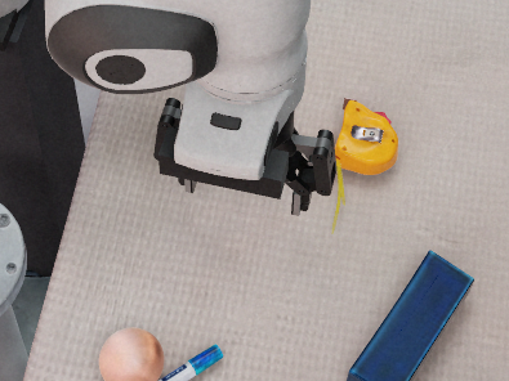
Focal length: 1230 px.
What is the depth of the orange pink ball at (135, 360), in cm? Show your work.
Physical span: about 6.1 cm
Opposite edges: (99, 360), (164, 360)
Span in the image = 164 - 99 = 65 px
Depth = focal length * physical span / span in the image = 1230 * 6.1 / 65 = 115.4 cm
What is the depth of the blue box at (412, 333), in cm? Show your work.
Physical span: about 5.5 cm
Opposite edges: (385, 316), (434, 348)
Span in the image = sqrt((434 - 385)^2 + (348 - 316)^2) = 59 px
Depth = focal length * physical span / span in the image = 1230 * 5.5 / 59 = 114.7 cm
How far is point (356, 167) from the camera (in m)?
1.32
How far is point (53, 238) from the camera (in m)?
1.81
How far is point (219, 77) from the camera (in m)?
0.85
